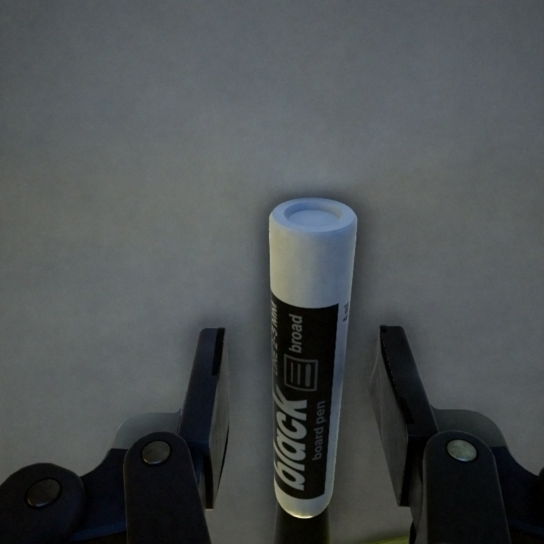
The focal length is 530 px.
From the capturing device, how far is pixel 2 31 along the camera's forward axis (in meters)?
0.10

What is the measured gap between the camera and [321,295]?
11.1 cm

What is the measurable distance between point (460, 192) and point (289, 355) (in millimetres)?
53

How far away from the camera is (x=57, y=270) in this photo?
129 mm

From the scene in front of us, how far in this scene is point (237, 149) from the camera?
0.11 m

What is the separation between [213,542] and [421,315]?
11.3 centimetres

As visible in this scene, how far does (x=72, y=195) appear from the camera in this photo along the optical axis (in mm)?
119

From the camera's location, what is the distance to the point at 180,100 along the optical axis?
108 millimetres

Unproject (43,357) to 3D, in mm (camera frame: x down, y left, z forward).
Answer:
(23, 61, 143)

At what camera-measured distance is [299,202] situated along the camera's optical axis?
116 mm

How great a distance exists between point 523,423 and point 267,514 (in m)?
0.09

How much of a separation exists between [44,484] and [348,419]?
92 millimetres

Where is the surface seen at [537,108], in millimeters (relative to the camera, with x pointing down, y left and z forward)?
(-34, -55, 109)

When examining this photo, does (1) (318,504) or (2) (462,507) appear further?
(1) (318,504)

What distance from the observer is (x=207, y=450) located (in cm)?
9.8

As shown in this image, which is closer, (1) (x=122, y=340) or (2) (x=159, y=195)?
(2) (x=159, y=195)

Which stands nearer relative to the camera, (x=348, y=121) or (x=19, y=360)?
(x=348, y=121)

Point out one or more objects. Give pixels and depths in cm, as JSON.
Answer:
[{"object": "black whiteboard marker", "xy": [317, 287], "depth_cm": 11.0}]
